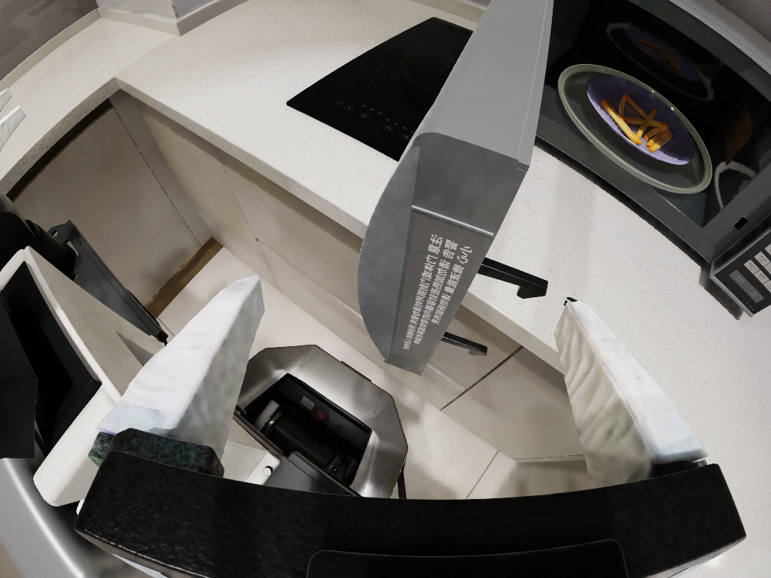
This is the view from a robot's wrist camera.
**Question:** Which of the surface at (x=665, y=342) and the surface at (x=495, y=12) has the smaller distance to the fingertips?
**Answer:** The surface at (x=495, y=12)

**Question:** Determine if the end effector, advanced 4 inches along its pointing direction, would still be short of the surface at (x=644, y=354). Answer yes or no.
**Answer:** Yes

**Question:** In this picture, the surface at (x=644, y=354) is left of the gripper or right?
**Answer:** Right

